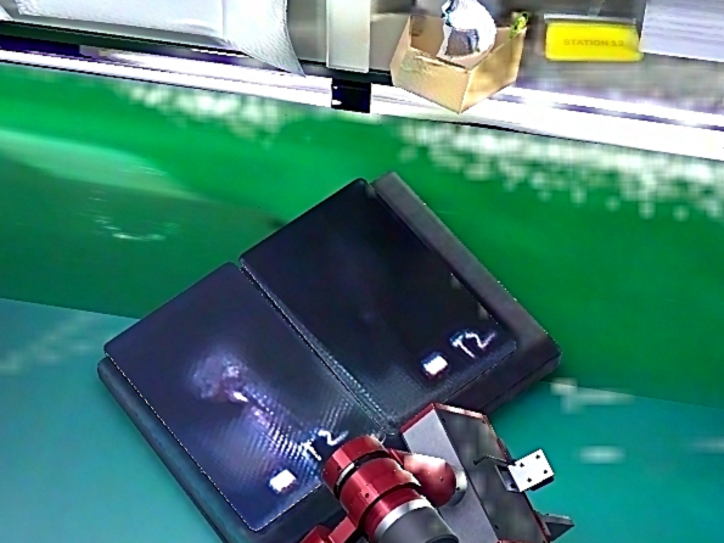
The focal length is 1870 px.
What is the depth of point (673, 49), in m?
1.890
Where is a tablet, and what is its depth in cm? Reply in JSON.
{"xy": [383, 341], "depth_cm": 188.3}
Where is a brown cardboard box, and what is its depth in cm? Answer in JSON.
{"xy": [422, 45], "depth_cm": 198.3}
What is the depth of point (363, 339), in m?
1.885
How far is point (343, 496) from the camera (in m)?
1.517
